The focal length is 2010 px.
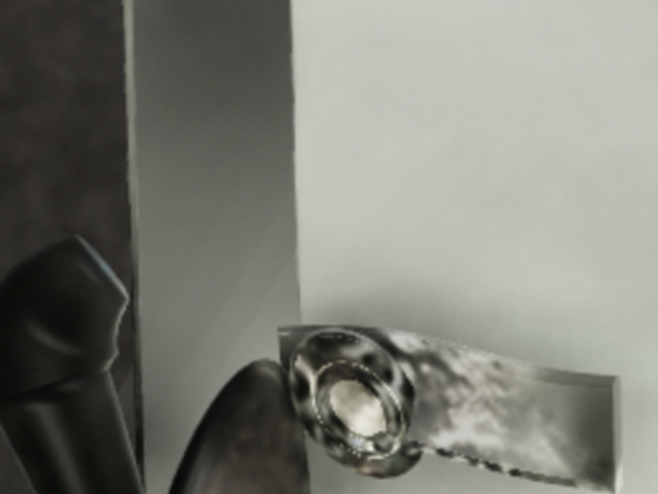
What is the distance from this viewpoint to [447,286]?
6.04 inches

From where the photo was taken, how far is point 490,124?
0.501 feet

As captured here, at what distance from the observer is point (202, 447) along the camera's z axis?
0.145 meters

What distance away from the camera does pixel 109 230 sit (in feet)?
2.987

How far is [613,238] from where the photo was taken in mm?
154

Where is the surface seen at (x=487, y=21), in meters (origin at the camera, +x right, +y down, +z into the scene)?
(0.012, -0.017, 0.152)

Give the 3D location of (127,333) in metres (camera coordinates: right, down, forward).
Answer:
(-0.092, 0.040, 0.920)

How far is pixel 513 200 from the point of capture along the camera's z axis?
0.153 m

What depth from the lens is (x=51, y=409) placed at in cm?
14.7

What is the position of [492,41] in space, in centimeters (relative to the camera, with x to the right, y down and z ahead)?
(1.2, -1.5, 15.2)

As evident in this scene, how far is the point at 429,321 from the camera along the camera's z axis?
0.504ft

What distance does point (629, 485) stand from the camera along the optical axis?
156 millimetres
